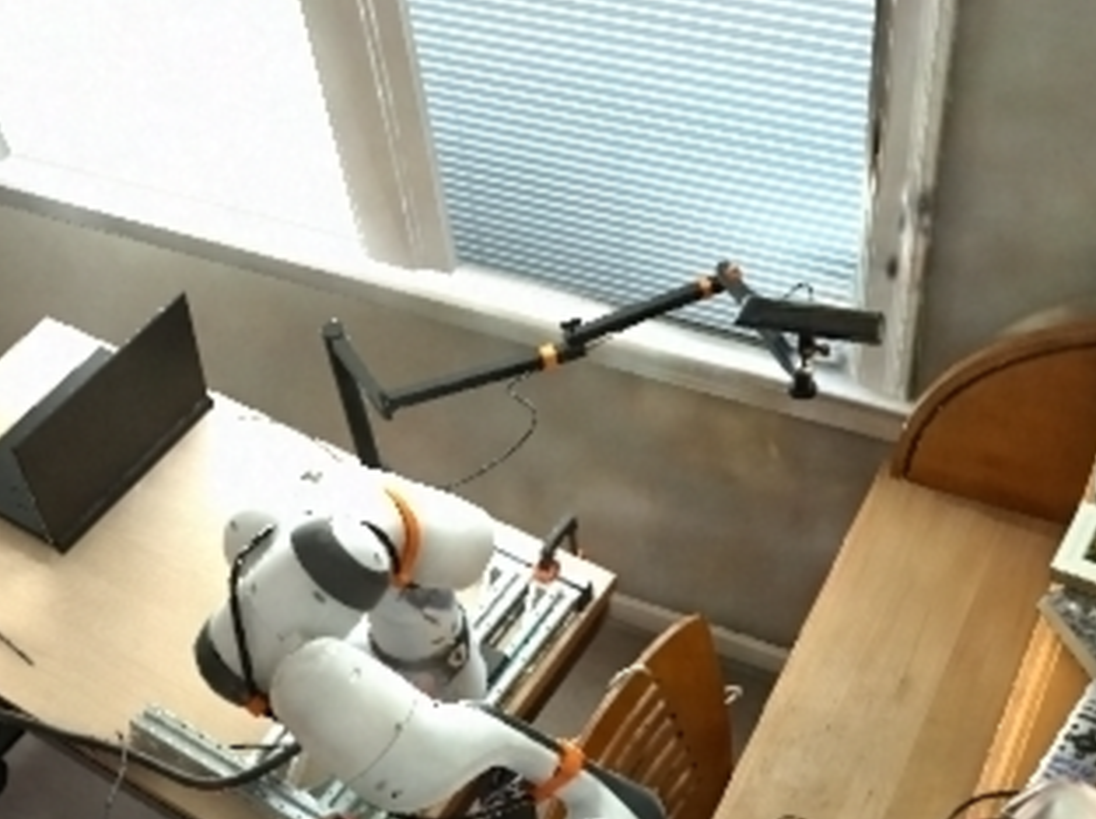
Along its longest axis, the laptop located at (50, 460) measures 41 centimeters.
The book located at (1087, 621) lies at roughly 145 centimeters from the camera.
